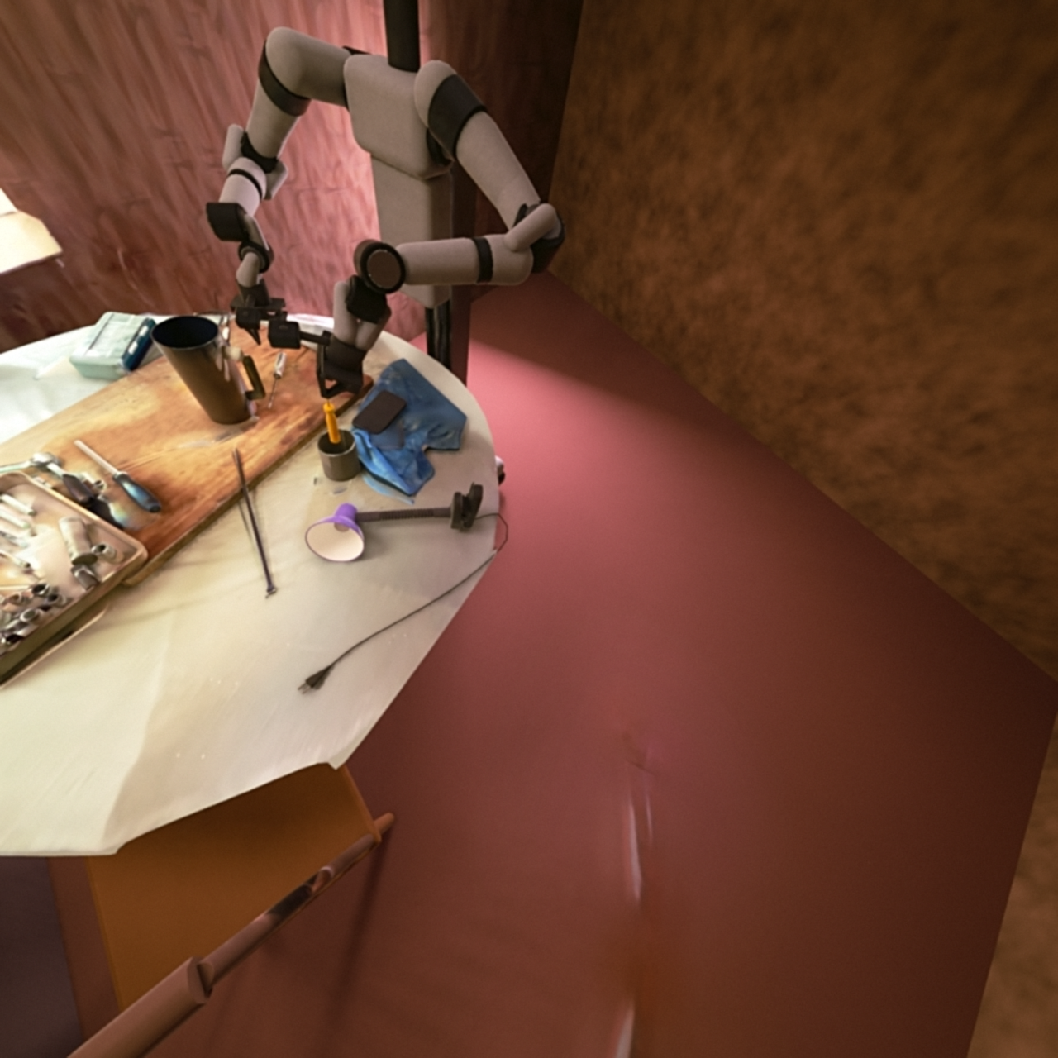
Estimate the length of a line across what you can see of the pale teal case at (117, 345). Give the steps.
Physical size ≈ 20.6 cm
Endpoints: (91, 378), (141, 316)
Size in pixels = √((141 − 91)² + (378 − 316)²) = 80 px
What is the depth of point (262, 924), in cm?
44.2
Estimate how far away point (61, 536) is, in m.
0.710
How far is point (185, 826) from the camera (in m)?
0.774
